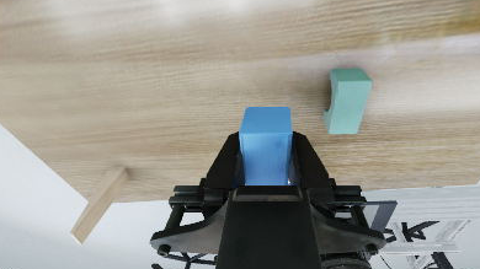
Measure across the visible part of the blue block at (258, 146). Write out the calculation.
Actual span ≈ 2.9 cm
Edge pixels: (240, 146), (291, 146)
Apparent span = 291 - 240 = 51 px
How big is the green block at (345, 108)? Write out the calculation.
Actual span ≈ 6.6 cm
Edge pixels: (342, 133), (352, 68)
Apparent span = sqrt((352 - 342)^2 + (133 - 68)^2) = 66 px
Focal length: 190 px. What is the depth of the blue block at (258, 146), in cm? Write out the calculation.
Depth = focal length * actual span / apparent span = 190 * 2.9 / 51 = 10.8 cm
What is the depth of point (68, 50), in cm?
18.5
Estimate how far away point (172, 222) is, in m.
0.09
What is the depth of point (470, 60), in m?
0.18
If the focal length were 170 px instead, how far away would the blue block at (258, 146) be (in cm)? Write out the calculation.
Depth = focal length * actual span / apparent span = 170 * 2.9 / 51 = 9.7 cm
